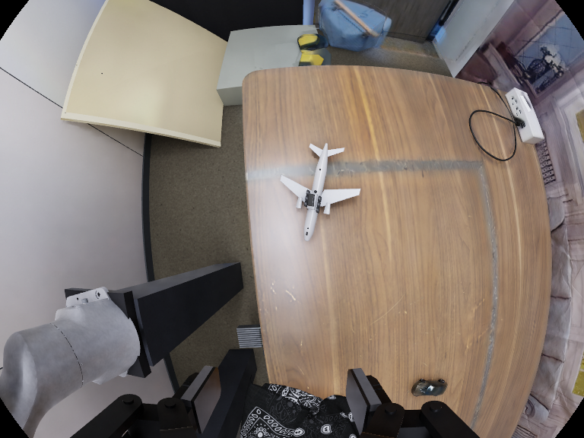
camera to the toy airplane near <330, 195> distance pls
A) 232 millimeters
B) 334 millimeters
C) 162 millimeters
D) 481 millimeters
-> B
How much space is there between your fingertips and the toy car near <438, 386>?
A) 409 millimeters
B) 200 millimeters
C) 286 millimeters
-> A
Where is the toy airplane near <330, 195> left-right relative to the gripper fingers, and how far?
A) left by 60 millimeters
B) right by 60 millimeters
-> B
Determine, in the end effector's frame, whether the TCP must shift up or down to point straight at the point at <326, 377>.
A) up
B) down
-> B
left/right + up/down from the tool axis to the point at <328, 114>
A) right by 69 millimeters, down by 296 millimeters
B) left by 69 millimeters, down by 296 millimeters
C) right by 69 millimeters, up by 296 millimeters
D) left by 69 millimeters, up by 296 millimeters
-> C
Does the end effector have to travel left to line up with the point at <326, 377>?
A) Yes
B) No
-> B
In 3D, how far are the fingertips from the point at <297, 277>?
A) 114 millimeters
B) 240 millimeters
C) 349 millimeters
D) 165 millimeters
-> B
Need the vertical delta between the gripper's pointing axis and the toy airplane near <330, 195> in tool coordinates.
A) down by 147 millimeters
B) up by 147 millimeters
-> B
